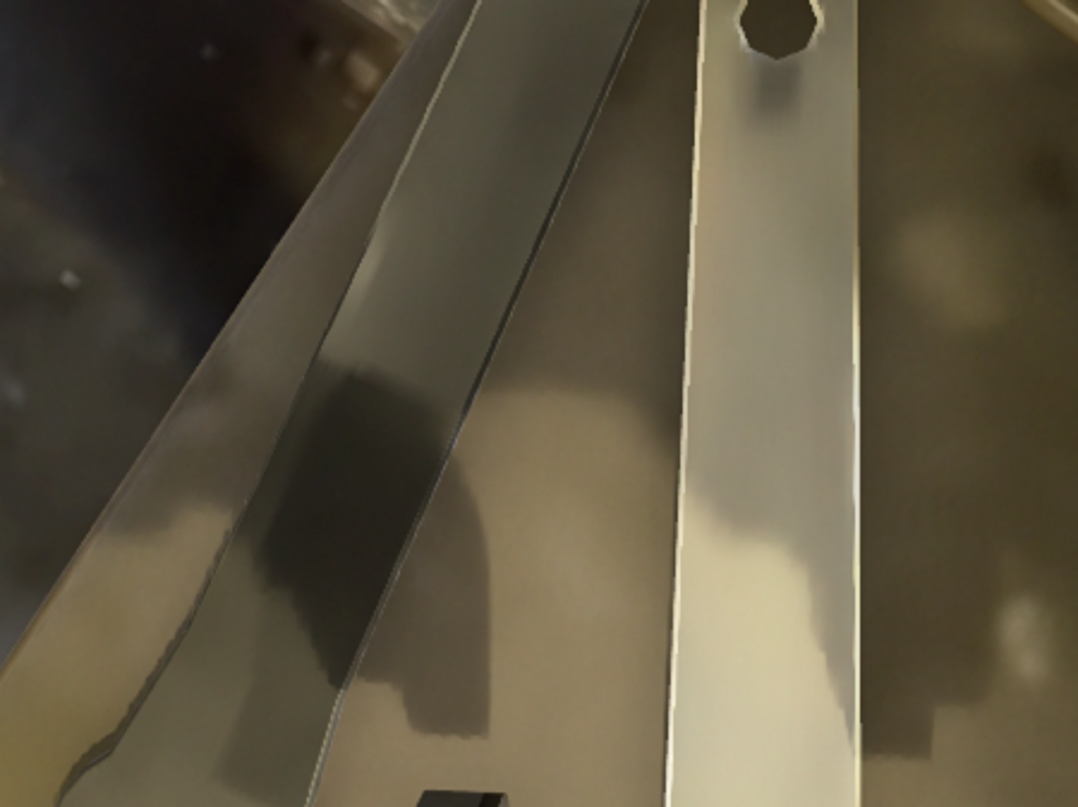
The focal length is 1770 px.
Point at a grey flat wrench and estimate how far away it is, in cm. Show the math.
Location: (782, 264)
Endpoints: (683, 390), (860, 390)
Apparent span = 860 - 683 = 177 px
Real span ~ 1.7 cm
Distance = focal length * real span / apparent span = 1770 * 1.7 / 177 = 17.0 cm
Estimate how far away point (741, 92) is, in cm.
16.9
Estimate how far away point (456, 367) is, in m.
0.174
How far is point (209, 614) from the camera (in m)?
0.178
